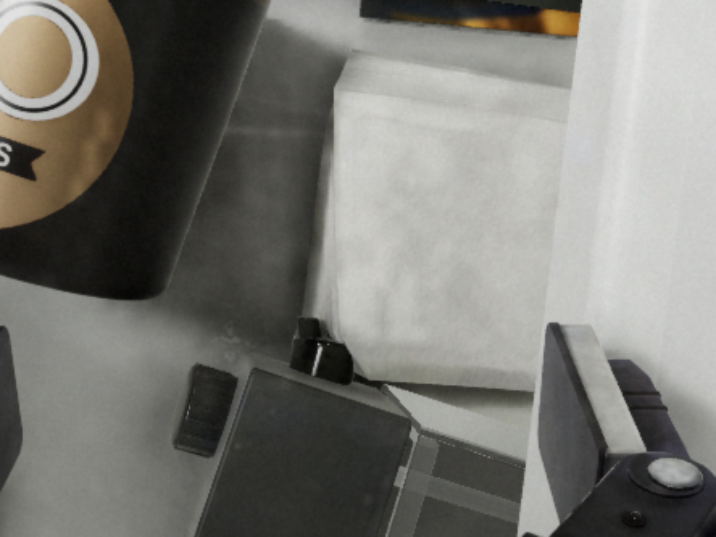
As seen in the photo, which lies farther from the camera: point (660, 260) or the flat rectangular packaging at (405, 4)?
flat rectangular packaging at (405, 4)
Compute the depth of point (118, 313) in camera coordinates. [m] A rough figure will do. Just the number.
0.37
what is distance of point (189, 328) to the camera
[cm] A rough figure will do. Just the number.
37
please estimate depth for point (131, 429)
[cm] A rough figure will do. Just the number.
37
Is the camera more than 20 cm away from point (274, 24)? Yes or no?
Yes
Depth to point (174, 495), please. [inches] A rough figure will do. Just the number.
15
